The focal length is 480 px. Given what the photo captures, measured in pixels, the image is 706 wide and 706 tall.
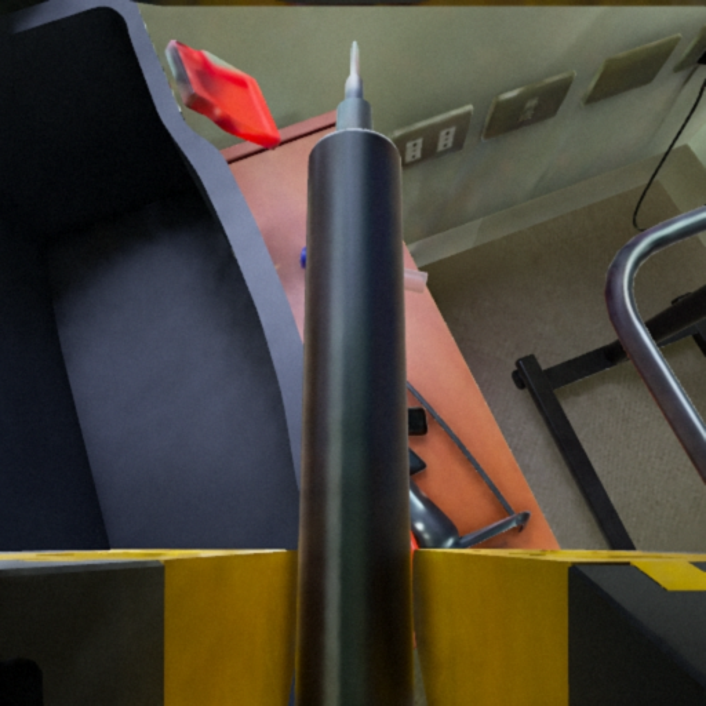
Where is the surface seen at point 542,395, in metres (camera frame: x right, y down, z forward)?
(0.334, 0.074, 0.844)

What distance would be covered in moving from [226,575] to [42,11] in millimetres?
338

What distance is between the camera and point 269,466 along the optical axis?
0.34 m

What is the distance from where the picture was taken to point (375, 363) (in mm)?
81

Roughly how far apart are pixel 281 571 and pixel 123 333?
35.1cm

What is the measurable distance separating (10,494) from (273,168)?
308mm

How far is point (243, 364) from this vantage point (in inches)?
14.27

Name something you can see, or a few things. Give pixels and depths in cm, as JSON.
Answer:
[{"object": "pen screwdriver", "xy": [350, 379], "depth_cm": 8.0}]

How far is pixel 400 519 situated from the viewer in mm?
78

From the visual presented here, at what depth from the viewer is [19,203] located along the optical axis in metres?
0.35

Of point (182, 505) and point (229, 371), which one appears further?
point (229, 371)

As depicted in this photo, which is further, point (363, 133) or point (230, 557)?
point (363, 133)

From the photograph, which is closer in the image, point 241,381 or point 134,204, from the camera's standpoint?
point 241,381

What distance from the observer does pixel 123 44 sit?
28.3 cm

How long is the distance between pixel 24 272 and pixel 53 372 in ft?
0.27

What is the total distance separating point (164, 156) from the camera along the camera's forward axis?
14.51 inches

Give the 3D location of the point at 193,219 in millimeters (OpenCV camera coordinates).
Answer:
(-133, -111, 400)

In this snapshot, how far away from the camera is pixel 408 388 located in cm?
34.3
